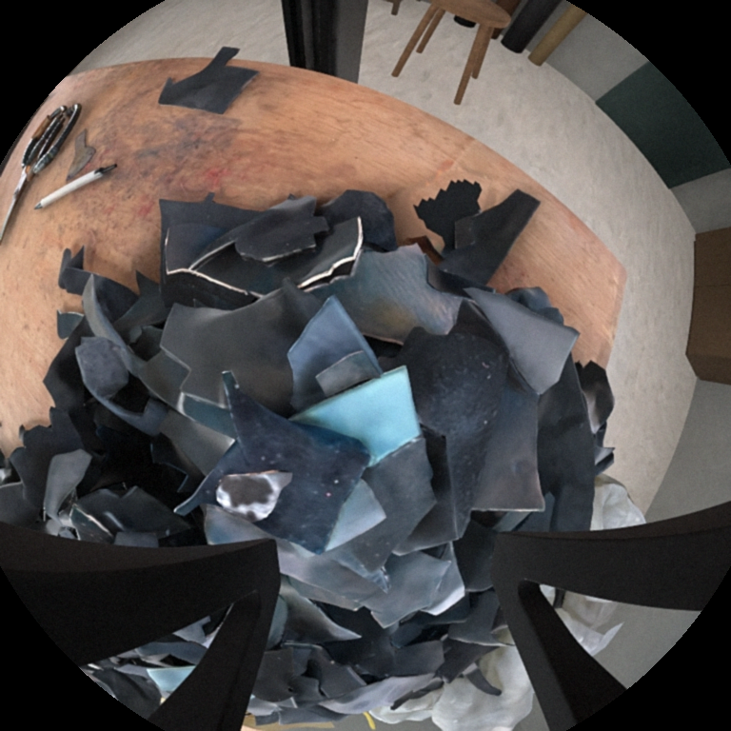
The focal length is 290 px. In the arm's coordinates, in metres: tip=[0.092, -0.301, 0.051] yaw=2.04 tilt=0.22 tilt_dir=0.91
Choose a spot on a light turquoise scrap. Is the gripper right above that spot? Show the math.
Light turquoise scrap: at (392, 412)
Where the gripper would land: (370, 488)
Offset right in the image ≈ 0.007 m
Offset up in the image ≈ 0.028 m
Image right, in the arm's axes = (cos(yaw), sin(yaw)) = (cos(2.04), sin(2.04)) = (-0.452, 0.892)
Image up, in the arm's axes = (-sin(yaw), cos(yaw)) = (-0.892, -0.452)
Move = offset right × image right + offset up × image up = 0.007 × (-0.452, 0.892) + 0.028 × (-0.892, -0.452) = (-0.028, -0.006) m
Target = tip + move = (0.092, -0.301) + (-0.028, -0.006) = (0.064, -0.307) m
Distance to move = √((-0.028)² + (-0.006)²) = 0.029 m
Lined up (within 0.02 m)? 0.029 ≥ 0.02, so no
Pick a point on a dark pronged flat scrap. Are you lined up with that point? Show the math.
Dark pronged flat scrap: at (215, 88)
Where the gripper would land: (370, 488)
Offset right in the image ≈ -0.124 m
Offset up in the image ≈ 0.279 m
Image right, in the arm's axes = (cos(yaw), sin(yaw)) = (cos(2.04), sin(2.04)) = (-0.452, 0.892)
Image up, in the arm's axes = (-sin(yaw), cos(yaw)) = (-0.892, -0.452)
Move = offset right × image right + offset up × image up = -0.124 × (-0.452, 0.892) + 0.279 × (-0.892, -0.452) = (-0.193, -0.237) m
Target = tip + move = (0.092, -0.301) + (-0.193, -0.237) = (-0.101, -0.538) m
Distance to move = √((-0.193)² + (-0.237)²) = 0.306 m
Lined up (within 0.02 m)? 0.306 ≥ 0.02, so no
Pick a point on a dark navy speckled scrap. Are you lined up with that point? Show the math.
Dark navy speckled scrap: at (322, 457)
Where the gripper would land: (370, 488)
Offset right in the image ≈ -0.017 m
Offset up in the image ≈ 0.015 m
Image right, in the arm's axes = (cos(yaw), sin(yaw)) = (cos(2.04), sin(2.04)) = (-0.452, 0.892)
Image up, in the arm's axes = (-sin(yaw), cos(yaw)) = (-0.892, -0.452)
Move = offset right × image right + offset up × image up = -0.017 × (-0.452, 0.892) + 0.015 × (-0.892, -0.452) = (-0.006, -0.022) m
Target = tip + move = (0.092, -0.301) + (-0.006, -0.022) = (0.086, -0.323) m
Distance to move = √((-0.006)² + (-0.022)²) = 0.023 m
Lined up (within 0.02 m)? 0.023 ≥ 0.02, so no
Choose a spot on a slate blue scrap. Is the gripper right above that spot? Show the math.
Slate blue scrap: at (312, 360)
Where the gripper would land: (370, 488)
Offset right in the image ≈ -0.018 m
Offset up in the image ≈ 0.046 m
Image right, in the arm's axes = (cos(yaw), sin(yaw)) = (cos(2.04), sin(2.04)) = (-0.452, 0.892)
Image up, in the arm's axes = (-sin(yaw), cos(yaw)) = (-0.892, -0.452)
Move = offset right × image right + offset up × image up = -0.018 × (-0.452, 0.892) + 0.046 × (-0.892, -0.452) = (-0.033, -0.037) m
Target = tip + move = (0.092, -0.301) + (-0.033, -0.037) = (0.059, -0.338) m
Distance to move = √((-0.033)² + (-0.037)²) = 0.050 m
Lined up (within 0.02 m)? 0.050 ≥ 0.02, so no
